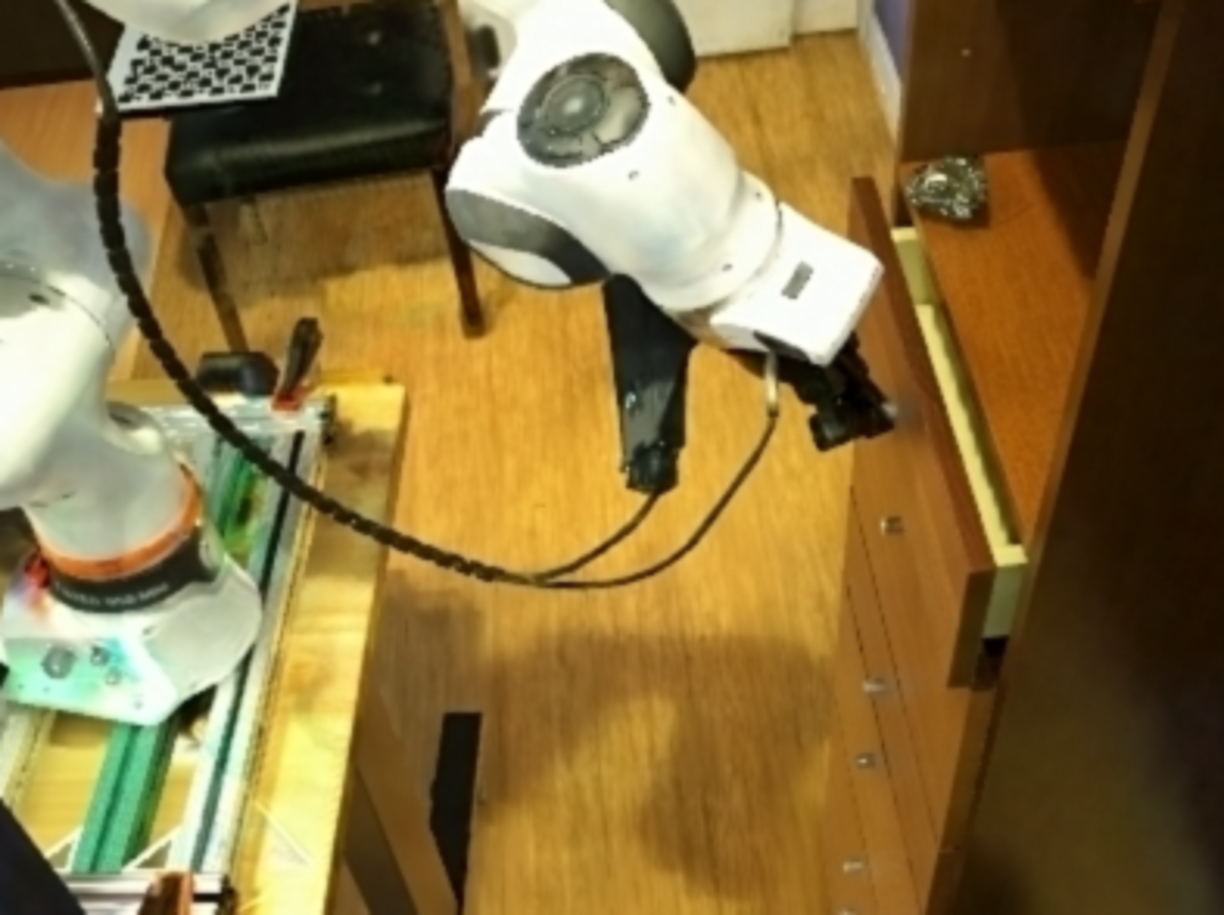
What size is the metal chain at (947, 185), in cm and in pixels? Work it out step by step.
Real size ≈ 4.8 cm
Endpoints: (910, 185), (986, 185)
Size in the image = 986 − 910 = 76 px
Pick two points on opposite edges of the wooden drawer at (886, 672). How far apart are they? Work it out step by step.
Real size ≈ 34.6 cm
Endpoints: (847, 519), (946, 906)
Size in the image = √((946 − 847)² + (906 − 519)²) = 399 px
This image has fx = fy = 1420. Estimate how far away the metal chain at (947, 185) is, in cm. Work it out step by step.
Depth = focal length × real size ÷ size in the image = 1420 × 4.8 ÷ 76 = 89.7 cm
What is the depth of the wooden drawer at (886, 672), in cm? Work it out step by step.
Depth = focal length × real size ÷ size in the image = 1420 × 34.6 ÷ 399 = 123.1 cm
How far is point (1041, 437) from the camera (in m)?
0.818
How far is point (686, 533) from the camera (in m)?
2.177
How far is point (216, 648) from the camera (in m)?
1.128
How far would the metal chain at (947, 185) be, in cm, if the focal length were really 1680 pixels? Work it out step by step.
Depth = focal length × real size ÷ size in the image = 1680 × 4.8 ÷ 76 = 106.1 cm
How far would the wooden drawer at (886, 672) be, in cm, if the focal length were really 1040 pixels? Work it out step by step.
Depth = focal length × real size ÷ size in the image = 1040 × 34.6 ÷ 399 = 90.2 cm
